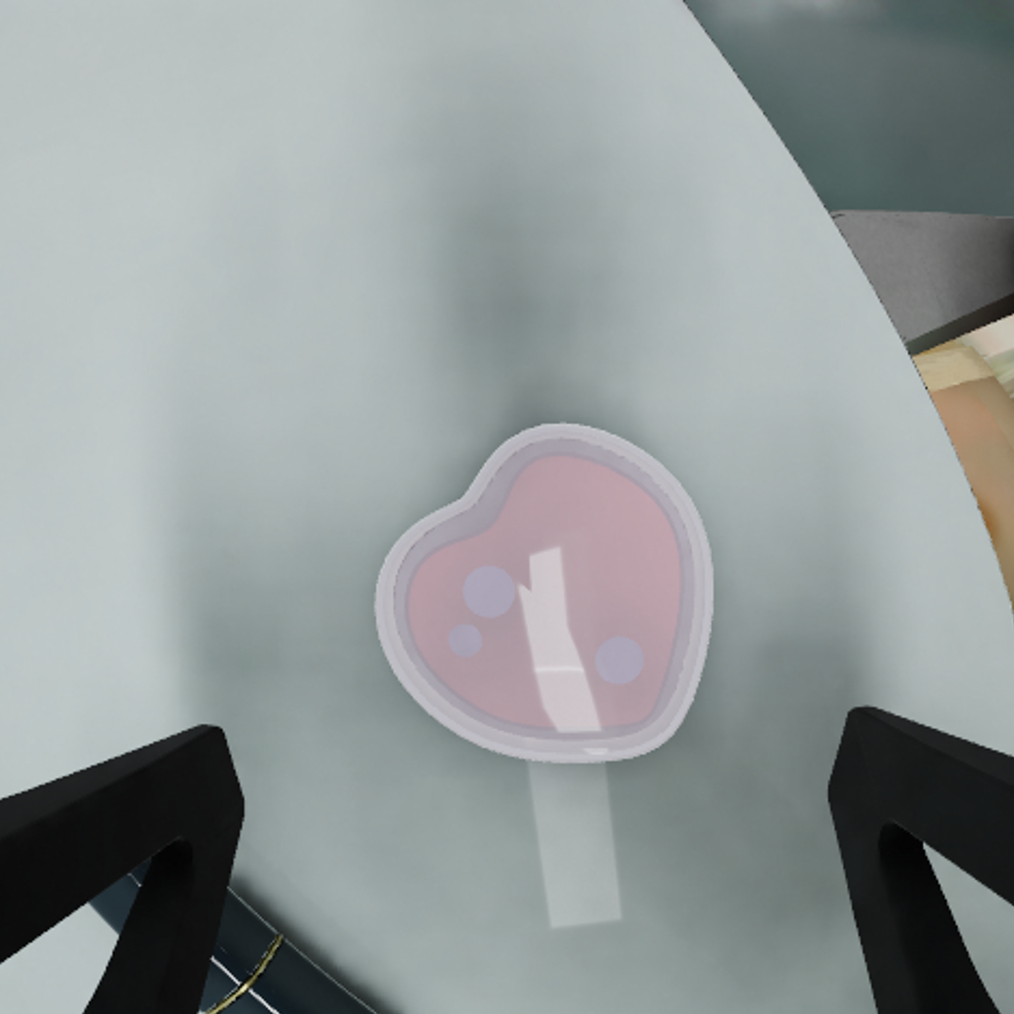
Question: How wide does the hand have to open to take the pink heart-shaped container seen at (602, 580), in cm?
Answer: 5.3 centimeters

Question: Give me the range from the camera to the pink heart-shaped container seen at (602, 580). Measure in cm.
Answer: 10.4 centimeters

